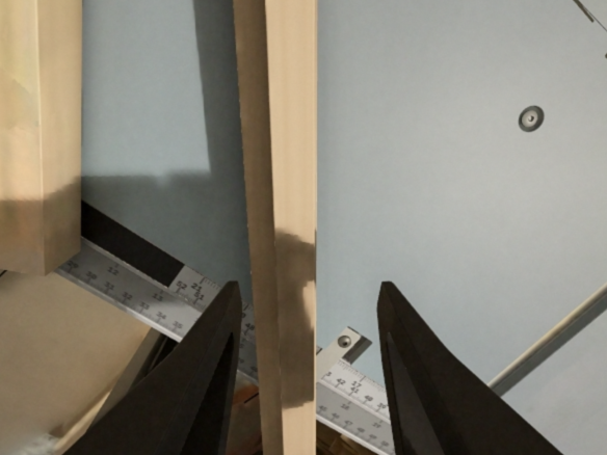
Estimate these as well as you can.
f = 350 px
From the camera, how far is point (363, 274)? 169 mm
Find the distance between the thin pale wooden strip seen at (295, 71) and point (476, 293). 140 mm
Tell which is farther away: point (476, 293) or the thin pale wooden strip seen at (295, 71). Point (476, 293)
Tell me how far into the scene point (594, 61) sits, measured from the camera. 137 mm
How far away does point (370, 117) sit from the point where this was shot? 143 mm
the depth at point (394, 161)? 150 mm
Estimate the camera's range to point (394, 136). 146 mm
